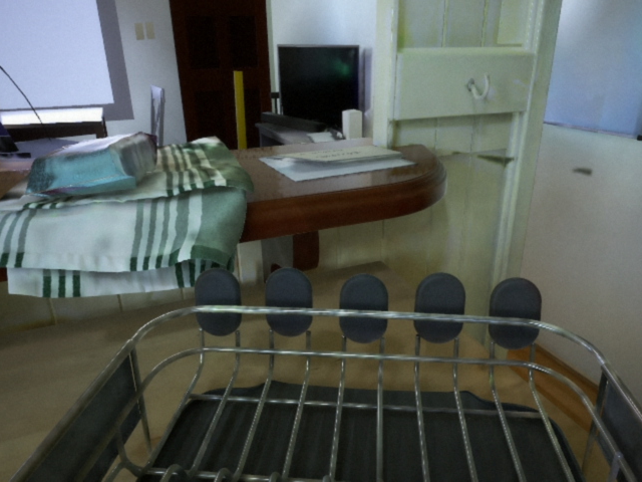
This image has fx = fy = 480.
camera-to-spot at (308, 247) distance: 55.1 centimeters
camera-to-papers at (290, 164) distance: 64.1 centimeters
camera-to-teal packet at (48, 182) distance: 46.8 centimeters
